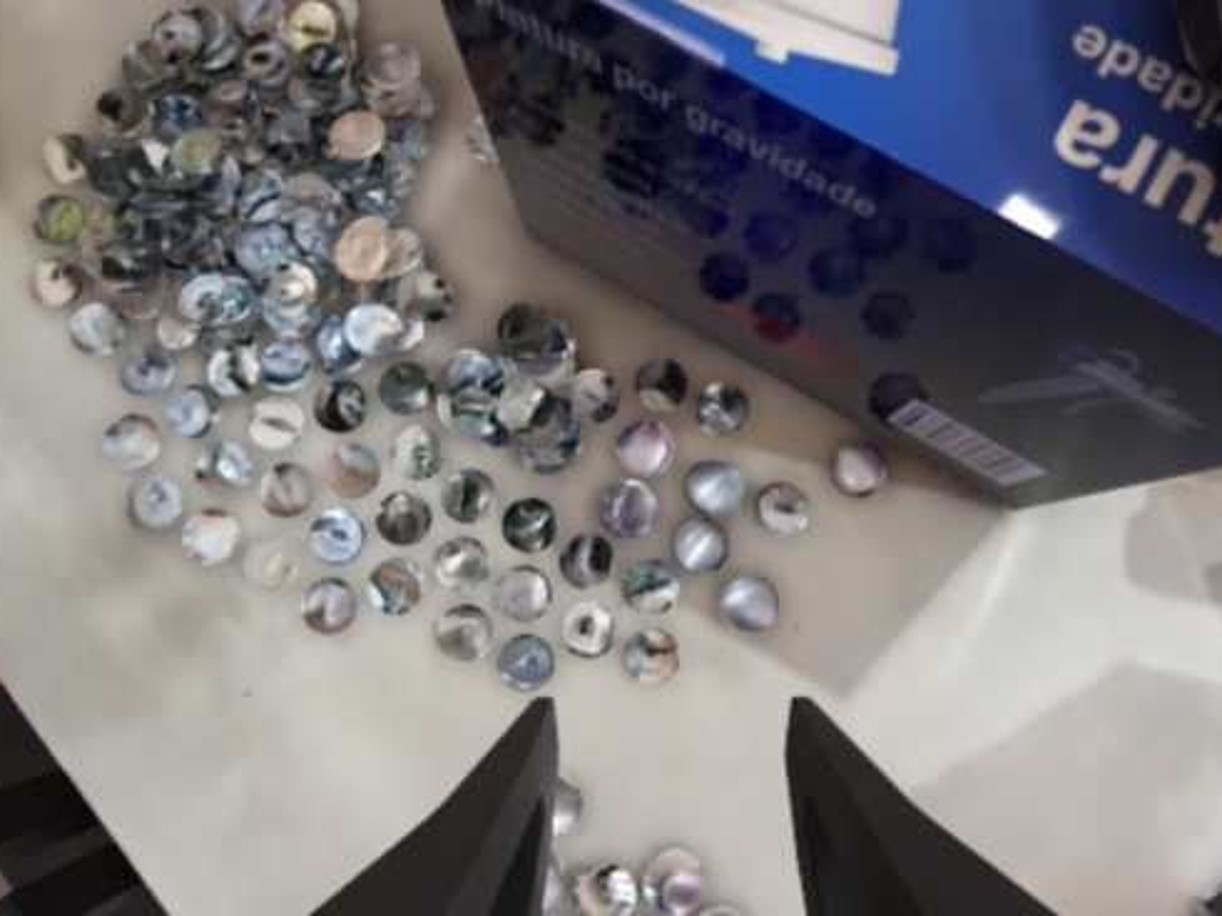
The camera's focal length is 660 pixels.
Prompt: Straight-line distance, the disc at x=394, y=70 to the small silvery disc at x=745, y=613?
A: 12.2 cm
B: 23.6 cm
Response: B

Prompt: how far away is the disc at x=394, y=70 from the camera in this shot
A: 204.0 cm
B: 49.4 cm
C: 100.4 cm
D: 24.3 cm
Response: D

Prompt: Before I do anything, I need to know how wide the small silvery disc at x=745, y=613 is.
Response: 2.2 cm

